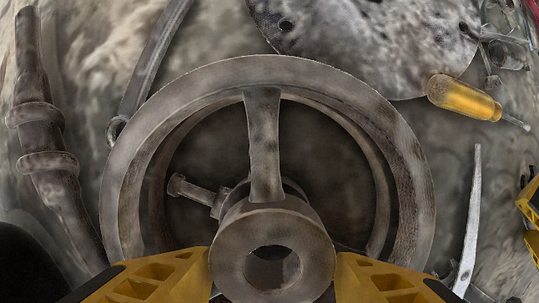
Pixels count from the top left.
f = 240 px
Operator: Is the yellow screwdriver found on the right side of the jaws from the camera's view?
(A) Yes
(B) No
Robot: A
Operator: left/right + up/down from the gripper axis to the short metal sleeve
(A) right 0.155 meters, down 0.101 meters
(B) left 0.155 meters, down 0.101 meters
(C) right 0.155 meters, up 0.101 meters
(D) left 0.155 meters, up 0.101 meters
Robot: C
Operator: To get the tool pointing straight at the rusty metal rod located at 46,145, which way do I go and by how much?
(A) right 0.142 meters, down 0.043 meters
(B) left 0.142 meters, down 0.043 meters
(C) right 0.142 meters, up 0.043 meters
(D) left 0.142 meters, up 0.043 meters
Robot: D
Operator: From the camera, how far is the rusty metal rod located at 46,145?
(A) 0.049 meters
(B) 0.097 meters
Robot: B
